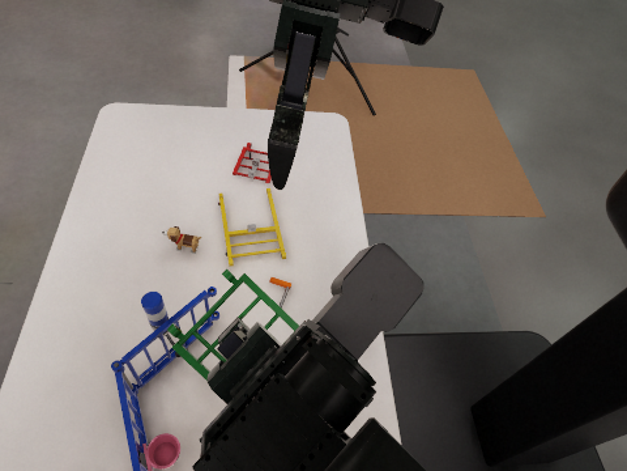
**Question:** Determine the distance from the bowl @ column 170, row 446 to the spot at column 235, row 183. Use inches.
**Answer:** It's about 20.9 in.

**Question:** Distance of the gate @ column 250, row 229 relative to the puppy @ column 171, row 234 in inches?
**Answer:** Approximately 5.8 in.

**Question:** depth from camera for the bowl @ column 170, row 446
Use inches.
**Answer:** That's 24.1 in.

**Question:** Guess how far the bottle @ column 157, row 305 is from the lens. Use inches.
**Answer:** I'd estimate 23.8 in.

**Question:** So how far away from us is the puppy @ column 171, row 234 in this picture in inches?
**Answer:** Estimated at 31.7 in.

